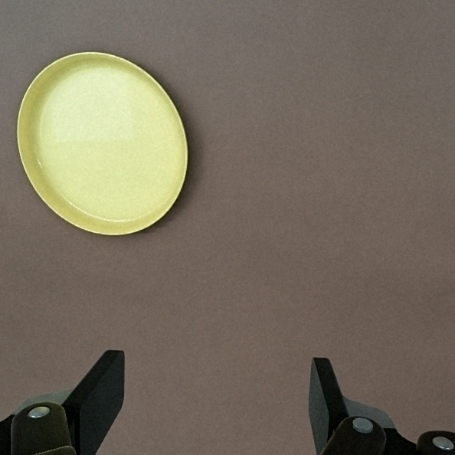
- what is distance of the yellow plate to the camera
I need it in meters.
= 0.439
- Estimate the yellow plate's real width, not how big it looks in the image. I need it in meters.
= 0.185
